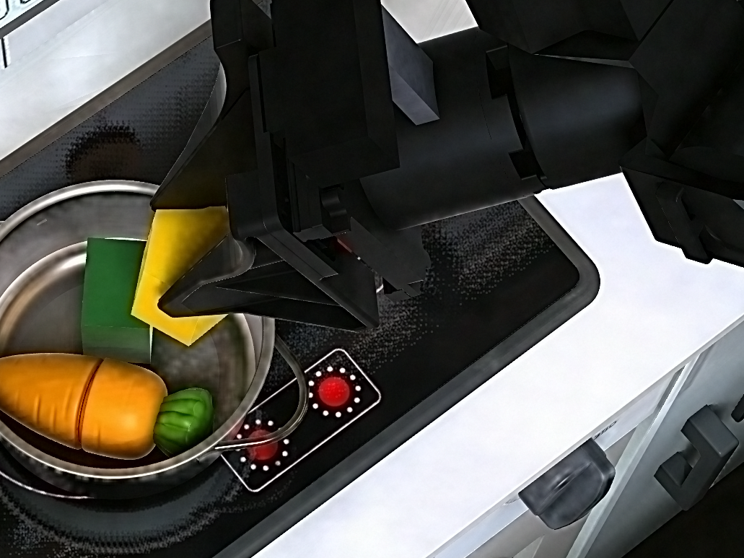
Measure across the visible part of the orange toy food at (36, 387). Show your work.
Real span ≈ 3.0 cm
Edge pixels: (27, 427), (45, 353)
Apparent span = √((45 − 27)² + (427 − 353)²) = 76 px
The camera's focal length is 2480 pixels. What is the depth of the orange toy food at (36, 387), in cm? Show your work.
Depth = focal length × real span / apparent span = 2480 × 3.0 / 76 = 97.9 cm
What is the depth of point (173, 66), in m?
1.044
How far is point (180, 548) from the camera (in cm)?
97.1
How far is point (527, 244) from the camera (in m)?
1.023
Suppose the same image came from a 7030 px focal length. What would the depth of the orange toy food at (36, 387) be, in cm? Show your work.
Depth = focal length × real span / apparent span = 7030 × 3.0 / 76 = 277.5 cm
